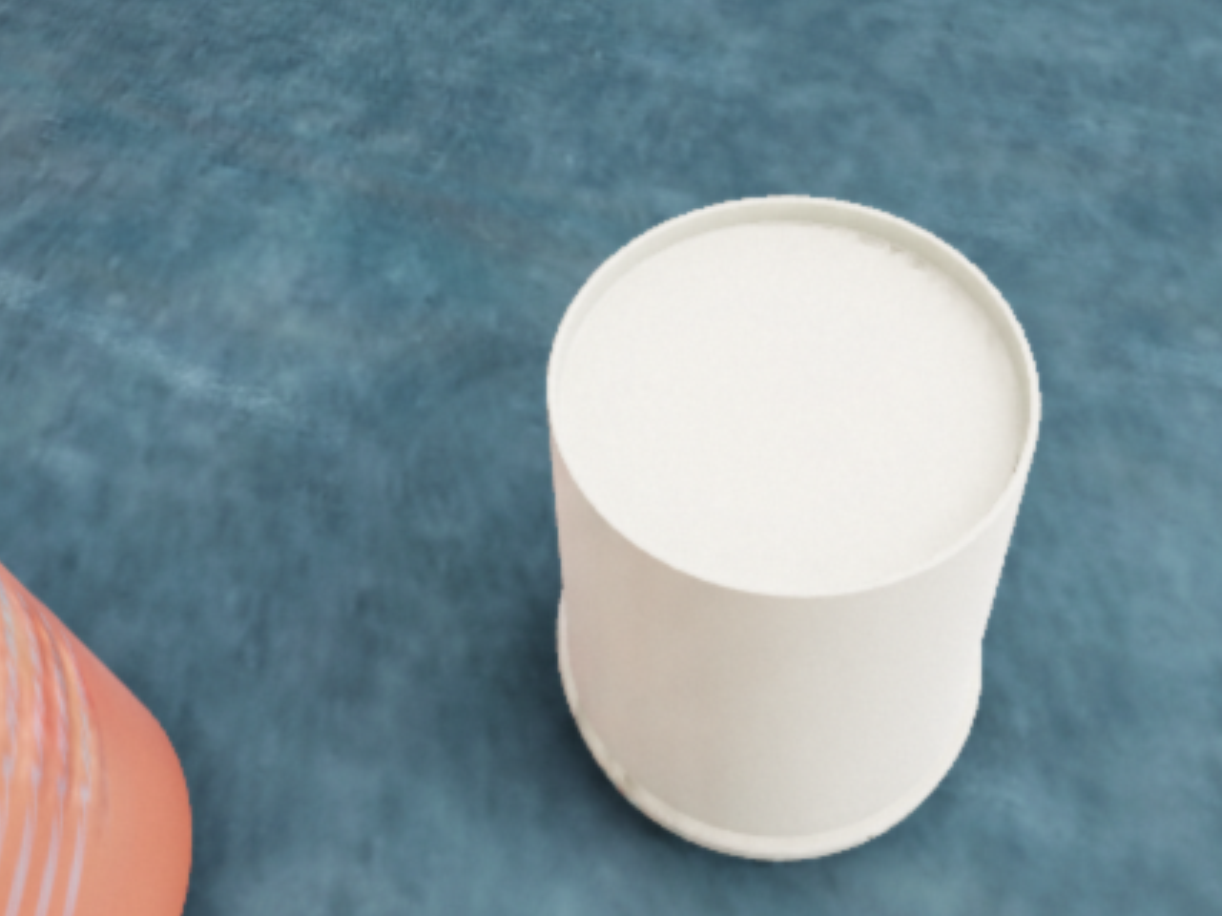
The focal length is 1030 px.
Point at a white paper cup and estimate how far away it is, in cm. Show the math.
Position in the image: (739, 442)
Edge pixels: (558, 526), (1012, 526)
Size in the image = 1012 - 558 = 454 px
Real size ≈ 5.0 cm
Distance = focal length · real size / size in the image = 1030 · 5.0 / 454 = 11.3 cm
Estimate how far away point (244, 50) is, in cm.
30.2
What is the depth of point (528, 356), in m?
0.232
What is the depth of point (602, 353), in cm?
12.5
